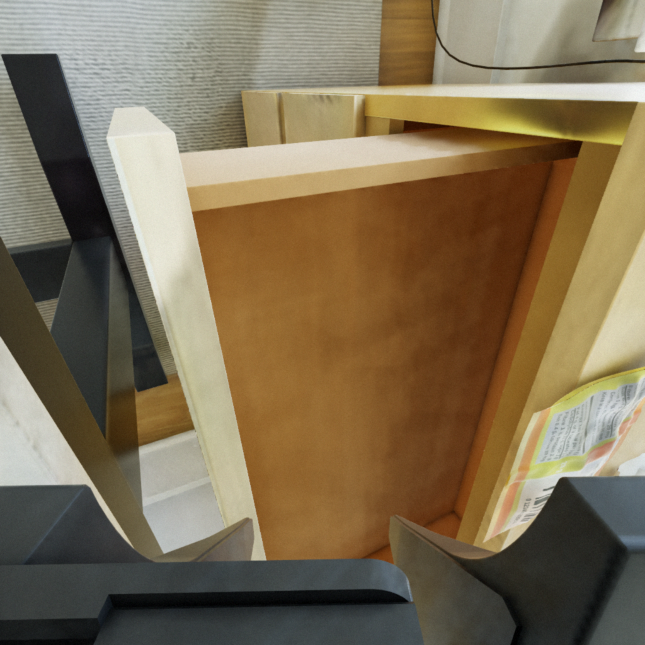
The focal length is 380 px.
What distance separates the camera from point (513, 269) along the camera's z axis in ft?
1.586

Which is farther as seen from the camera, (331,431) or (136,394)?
(136,394)

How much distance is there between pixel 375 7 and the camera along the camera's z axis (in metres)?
0.751

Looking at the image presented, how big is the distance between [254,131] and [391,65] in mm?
385

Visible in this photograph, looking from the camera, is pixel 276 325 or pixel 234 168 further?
pixel 276 325

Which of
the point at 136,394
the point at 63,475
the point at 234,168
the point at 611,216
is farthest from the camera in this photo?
the point at 136,394

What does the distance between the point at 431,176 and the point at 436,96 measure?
8.3 centimetres

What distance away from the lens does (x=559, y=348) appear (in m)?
0.212

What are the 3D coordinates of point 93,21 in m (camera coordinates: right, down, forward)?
(-0.363, -0.477, 0.595)

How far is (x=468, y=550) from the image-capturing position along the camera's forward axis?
0.302ft

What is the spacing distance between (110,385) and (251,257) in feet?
0.556

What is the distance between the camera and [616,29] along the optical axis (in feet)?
1.738

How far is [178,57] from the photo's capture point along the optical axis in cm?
66.0

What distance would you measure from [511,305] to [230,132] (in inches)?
24.31

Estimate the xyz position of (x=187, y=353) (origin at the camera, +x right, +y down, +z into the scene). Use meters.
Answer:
(-0.053, 0.012, 0.148)

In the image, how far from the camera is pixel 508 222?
0.438 meters

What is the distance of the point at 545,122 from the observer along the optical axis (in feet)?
0.681
